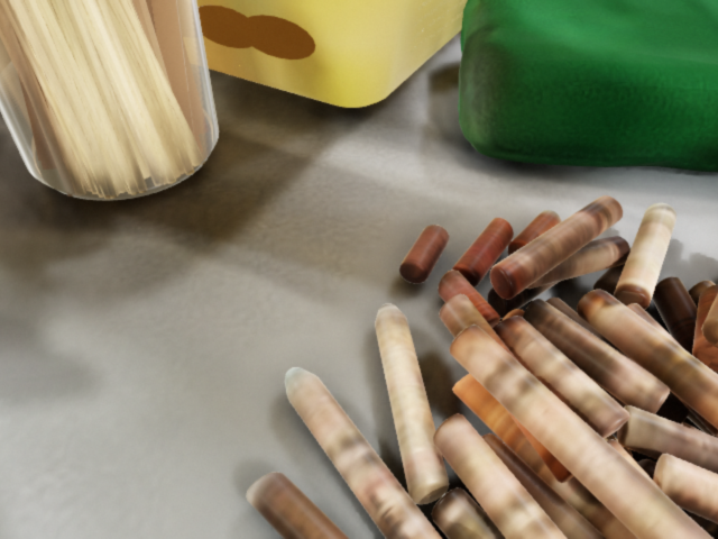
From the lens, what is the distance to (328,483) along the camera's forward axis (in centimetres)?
11.0

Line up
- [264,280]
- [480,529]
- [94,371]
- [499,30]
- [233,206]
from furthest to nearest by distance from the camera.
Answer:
1. [499,30]
2. [233,206]
3. [264,280]
4. [94,371]
5. [480,529]

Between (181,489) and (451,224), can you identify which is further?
(451,224)

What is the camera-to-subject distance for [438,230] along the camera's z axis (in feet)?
0.503

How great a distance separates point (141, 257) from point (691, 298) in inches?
5.88

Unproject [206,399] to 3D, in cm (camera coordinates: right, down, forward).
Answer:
(-3.5, 2.9, 12.2)

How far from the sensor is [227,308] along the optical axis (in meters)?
0.141

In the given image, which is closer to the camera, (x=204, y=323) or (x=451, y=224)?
(x=204, y=323)

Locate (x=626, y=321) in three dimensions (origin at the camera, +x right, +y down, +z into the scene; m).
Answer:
(0.057, 0.011, 0.117)

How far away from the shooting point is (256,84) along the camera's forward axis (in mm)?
228

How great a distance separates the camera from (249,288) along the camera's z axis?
14.7cm

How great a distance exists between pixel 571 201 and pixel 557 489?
4.02 inches

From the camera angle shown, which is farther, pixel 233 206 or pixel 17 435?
pixel 233 206

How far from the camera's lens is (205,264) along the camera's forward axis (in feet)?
0.499

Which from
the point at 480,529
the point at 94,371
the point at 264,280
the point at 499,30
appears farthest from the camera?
the point at 499,30

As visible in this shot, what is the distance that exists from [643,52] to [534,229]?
0.081m

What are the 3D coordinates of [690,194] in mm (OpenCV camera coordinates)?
(111, -25, 184)

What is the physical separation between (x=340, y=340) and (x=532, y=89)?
105 millimetres

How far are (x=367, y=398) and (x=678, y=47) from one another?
0.537 feet

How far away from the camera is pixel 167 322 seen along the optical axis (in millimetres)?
137

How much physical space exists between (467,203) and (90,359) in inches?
4.65

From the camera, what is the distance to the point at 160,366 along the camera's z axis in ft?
0.419

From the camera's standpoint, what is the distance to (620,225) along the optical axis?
0.171 metres
